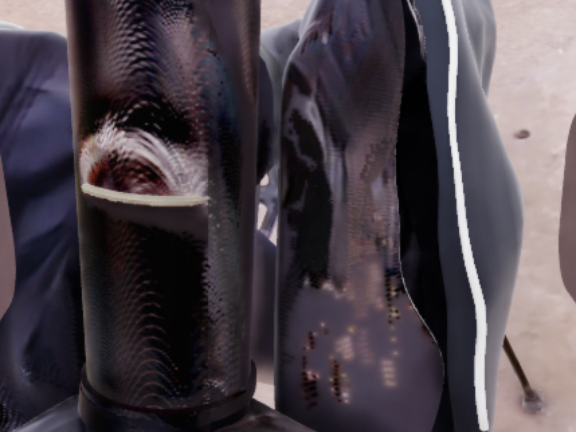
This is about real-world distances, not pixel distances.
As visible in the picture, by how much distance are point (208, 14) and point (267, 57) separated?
50mm

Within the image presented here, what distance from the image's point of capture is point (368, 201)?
243 millimetres

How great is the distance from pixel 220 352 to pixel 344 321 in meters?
0.039

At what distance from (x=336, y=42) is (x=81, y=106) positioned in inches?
3.03

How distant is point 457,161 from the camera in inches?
8.86

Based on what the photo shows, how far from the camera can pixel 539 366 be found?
1218mm

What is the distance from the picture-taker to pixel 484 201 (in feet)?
0.784

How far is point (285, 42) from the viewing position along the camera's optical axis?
0.904 ft

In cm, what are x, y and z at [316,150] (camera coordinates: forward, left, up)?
(24.7, -0.8, 1.8)

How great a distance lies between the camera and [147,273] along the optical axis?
0.219 meters

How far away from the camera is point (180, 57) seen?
0.204 meters

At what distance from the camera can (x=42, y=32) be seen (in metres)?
0.293

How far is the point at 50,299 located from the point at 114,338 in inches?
1.47

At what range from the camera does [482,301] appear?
9.18 inches

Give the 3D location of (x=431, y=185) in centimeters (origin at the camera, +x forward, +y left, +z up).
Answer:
(41.2, -6.8, 1.4)

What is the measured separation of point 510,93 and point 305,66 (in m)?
1.638

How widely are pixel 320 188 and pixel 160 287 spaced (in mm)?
55

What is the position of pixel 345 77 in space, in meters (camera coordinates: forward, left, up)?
(0.251, -0.017, 0.038)
